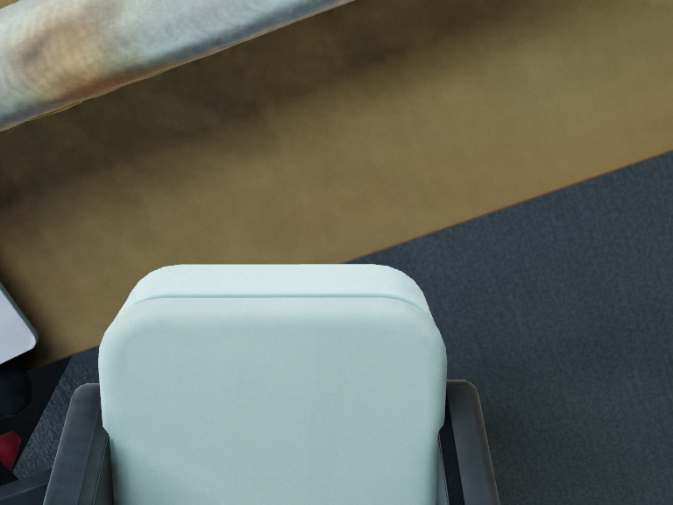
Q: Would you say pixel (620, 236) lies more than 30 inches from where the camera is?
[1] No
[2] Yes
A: [2] Yes
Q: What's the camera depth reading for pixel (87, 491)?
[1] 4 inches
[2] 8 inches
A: [1] 4 inches
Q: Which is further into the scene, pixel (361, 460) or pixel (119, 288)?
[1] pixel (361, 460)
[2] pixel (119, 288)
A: [2] pixel (119, 288)
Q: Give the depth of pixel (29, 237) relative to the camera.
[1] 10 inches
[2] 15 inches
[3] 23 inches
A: [3] 23 inches
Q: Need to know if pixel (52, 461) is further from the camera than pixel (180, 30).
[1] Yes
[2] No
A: [1] Yes
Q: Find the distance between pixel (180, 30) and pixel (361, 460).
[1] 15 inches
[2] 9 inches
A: [1] 15 inches
